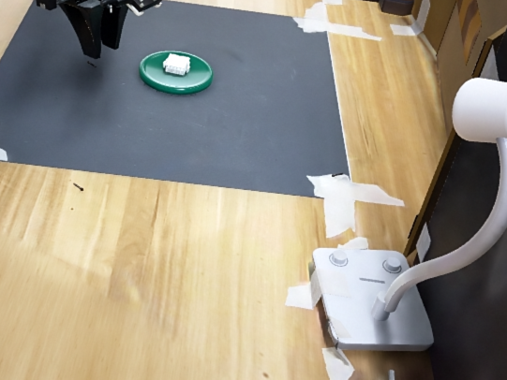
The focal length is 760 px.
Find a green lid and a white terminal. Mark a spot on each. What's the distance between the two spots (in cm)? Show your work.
Green lid: pixel (186, 82), depth ~ 88.4 cm
White terminal: pixel (179, 63), depth ~ 89.4 cm
Offset in the image plane ~ 2.6 cm
Depth offset = 89.4 - 88.4 = 1.0 cm
Straight-line distance = sqrt(offset in the image plane**2 + depth offset**2) = sqrt(2.6**2 + 1.0**2) = 2.8 cm
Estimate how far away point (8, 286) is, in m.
0.617
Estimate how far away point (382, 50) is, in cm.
102.7
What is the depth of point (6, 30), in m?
0.940
